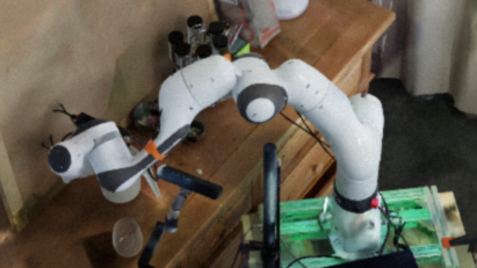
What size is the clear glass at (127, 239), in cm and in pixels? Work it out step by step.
Real size ~ 10.4 cm
Endpoints: (127, 217), (127, 257)
Size in the image = 257 - 217 = 40 px
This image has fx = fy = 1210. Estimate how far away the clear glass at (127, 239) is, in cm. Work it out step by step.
Distance from the camera = focal length * real size / size in the image = 1210 * 10.4 / 40 = 314.6 cm
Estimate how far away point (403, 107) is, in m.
4.735
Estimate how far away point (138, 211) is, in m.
3.275
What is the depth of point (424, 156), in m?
4.572
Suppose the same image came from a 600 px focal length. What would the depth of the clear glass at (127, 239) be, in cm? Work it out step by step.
Distance from the camera = focal length * real size / size in the image = 600 * 10.4 / 40 = 156.0 cm
